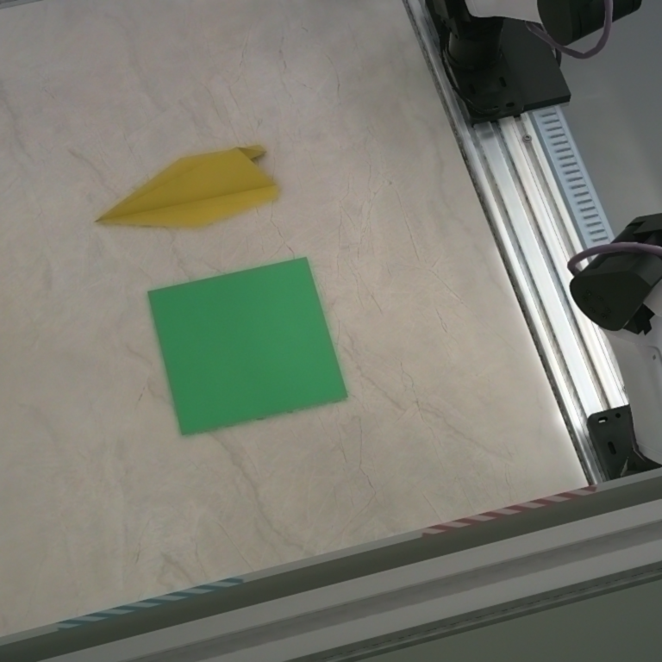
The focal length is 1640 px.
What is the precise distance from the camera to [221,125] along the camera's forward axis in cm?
201.1

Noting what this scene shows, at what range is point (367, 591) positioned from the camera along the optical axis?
751 mm

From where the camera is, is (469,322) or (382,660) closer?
(382,660)

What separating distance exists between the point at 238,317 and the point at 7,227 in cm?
30.2

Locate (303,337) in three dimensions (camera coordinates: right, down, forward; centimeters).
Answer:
(-3.1, 0.7, 186.7)

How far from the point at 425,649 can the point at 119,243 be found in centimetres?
108.5

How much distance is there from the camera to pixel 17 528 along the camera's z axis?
5.759 feet

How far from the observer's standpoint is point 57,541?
1.749 m

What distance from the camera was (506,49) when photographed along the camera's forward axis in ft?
6.729

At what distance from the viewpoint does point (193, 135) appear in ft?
6.572

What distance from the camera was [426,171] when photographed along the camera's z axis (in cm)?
198.2

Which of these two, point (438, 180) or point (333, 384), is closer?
point (333, 384)

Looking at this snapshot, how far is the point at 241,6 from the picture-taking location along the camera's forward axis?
2.100 meters

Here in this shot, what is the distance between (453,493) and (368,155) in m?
0.452

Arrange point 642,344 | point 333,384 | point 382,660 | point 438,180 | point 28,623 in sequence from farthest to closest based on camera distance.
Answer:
point 438,180, point 333,384, point 28,623, point 642,344, point 382,660

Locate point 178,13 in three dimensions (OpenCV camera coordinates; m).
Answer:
(-0.194, -0.406, 2.094)

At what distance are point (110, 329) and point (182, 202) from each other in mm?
185
